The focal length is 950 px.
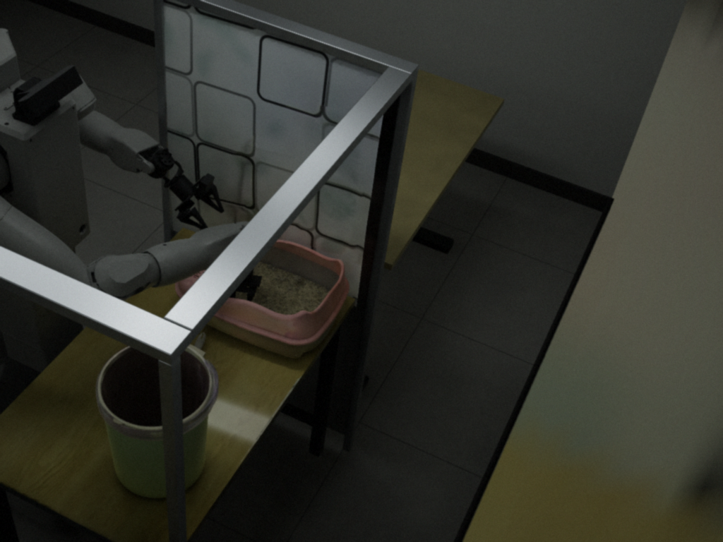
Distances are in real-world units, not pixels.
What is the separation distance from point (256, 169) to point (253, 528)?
3.977 feet

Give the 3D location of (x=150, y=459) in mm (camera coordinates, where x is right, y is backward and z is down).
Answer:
(-481, -2160, 428)

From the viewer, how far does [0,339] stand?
2.87 metres

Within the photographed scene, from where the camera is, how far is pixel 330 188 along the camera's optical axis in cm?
261.3

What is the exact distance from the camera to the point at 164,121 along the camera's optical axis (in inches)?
106.98

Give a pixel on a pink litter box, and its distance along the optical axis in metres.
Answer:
[267, 324], 2.569 metres

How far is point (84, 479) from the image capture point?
2311 mm

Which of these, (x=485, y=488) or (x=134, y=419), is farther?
(x=485, y=488)

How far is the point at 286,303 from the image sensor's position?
9.092 feet

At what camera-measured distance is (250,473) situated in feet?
10.70

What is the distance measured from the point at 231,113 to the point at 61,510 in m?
1.11

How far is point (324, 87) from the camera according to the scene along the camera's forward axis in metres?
2.40

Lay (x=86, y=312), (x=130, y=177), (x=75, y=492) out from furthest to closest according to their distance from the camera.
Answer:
(x=130, y=177) > (x=75, y=492) > (x=86, y=312)

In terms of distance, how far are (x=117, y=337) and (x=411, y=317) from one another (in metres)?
2.36

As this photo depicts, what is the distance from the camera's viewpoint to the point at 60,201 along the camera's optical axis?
2330 millimetres

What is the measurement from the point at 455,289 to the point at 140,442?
2.12 metres

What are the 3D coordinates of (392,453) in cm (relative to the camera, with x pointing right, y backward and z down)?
(11.2, -338.4, 65.1)

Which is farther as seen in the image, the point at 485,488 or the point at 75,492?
the point at 485,488
